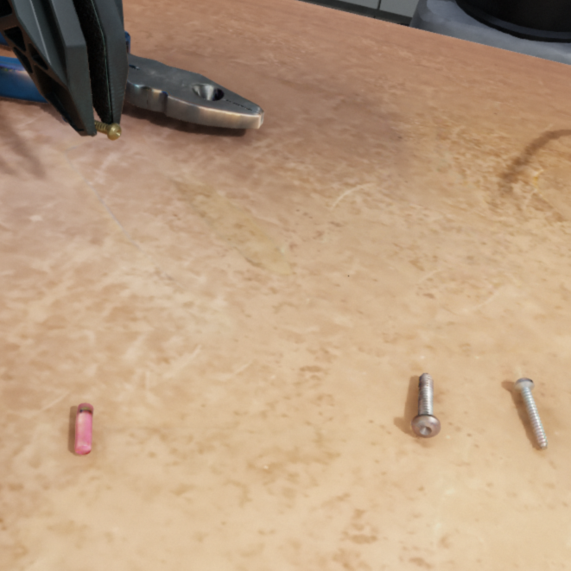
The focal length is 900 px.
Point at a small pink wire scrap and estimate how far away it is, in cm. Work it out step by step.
Pixel: (81, 428)
Edges: (82, 455), (85, 402)
Apparent span = √((85 - 82)² + (455 - 402)²) = 53 px
Actual span ≈ 1.4 cm
Distance = focal length · actual span / apparent span = 900 · 1.4 / 53 = 23.8 cm
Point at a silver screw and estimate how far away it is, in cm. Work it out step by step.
Pixel: (526, 394)
Edges: (520, 378), (547, 442)
Apparent span = √((547 - 520)² + (442 - 378)²) = 69 px
Actual span ≈ 2.0 cm
Distance = focal length · actual span / apparent span = 900 · 2.0 / 69 = 26.1 cm
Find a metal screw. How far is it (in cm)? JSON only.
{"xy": [432, 424], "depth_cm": 24.1}
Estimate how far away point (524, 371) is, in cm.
26.9
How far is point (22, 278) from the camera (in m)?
0.283
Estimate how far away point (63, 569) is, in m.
0.207
